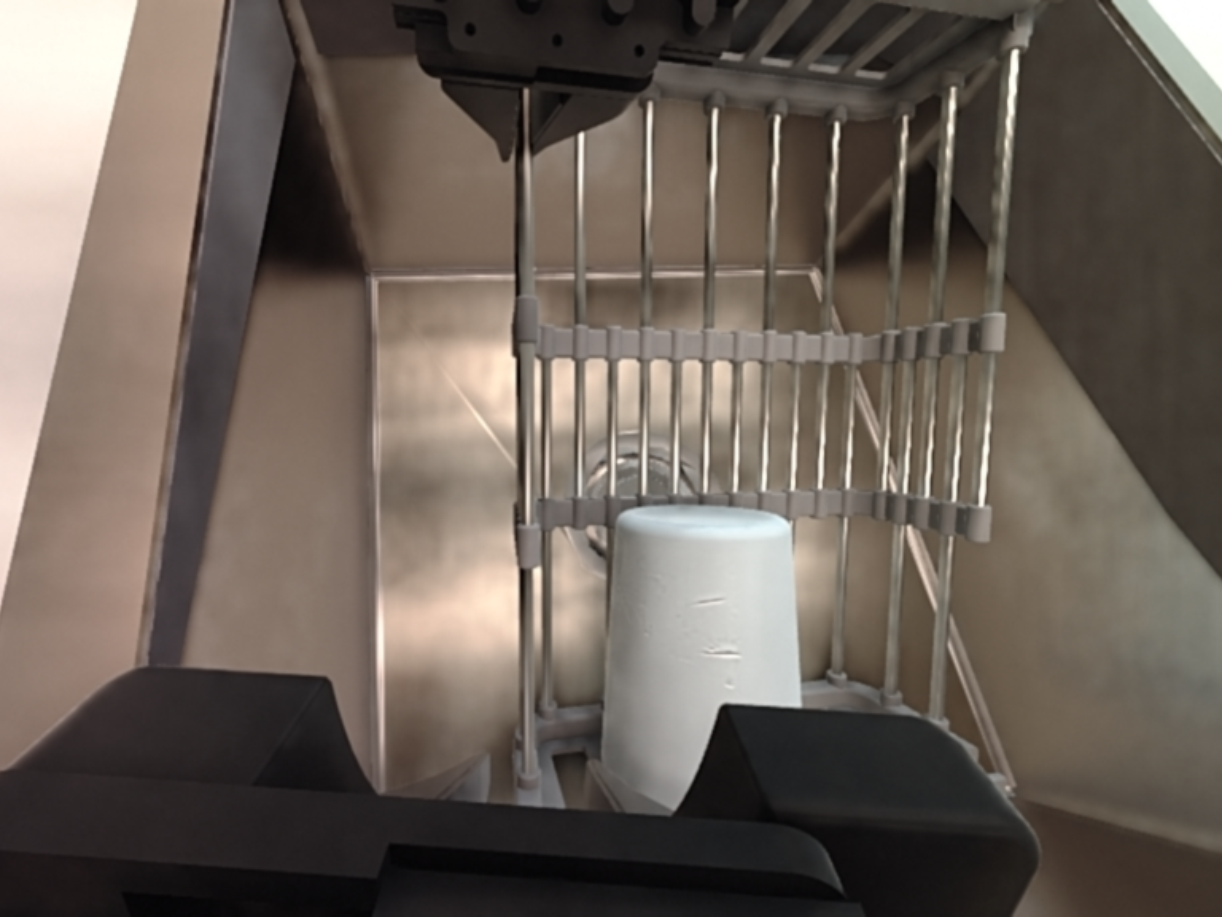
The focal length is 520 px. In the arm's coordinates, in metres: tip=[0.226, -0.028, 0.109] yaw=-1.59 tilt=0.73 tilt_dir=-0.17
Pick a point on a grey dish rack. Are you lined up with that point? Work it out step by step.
Grey dish rack: pixel (719, 81)
Spot straight below the gripper: (507, 713)
Offset right in the image ≈ 0.068 m
Offset up in the image ≈ 0.296 m
Image right, in the arm's axes = (cos(yaw), sin(yaw)) = (cos(-1.59), sin(-1.59)) = (-0.019, -1.000)
Image up, in the arm's axes = (-sin(yaw), cos(yaw)) = (1.000, -0.019)
Move = offset right · image right + offset up · image up = 0.068 · (-0.019, -1.000) + 0.296 · (1.000, -0.019) = (0.295, -0.074) m
Target = tip + move = (0.226, -0.028) + (0.295, -0.074) = (0.521, -0.102) m
Length of the move = √(0.295² + (-0.074)²) = 0.304 m
Lined up (within 0.02 m)? 0.304 ≥ 0.02, so no
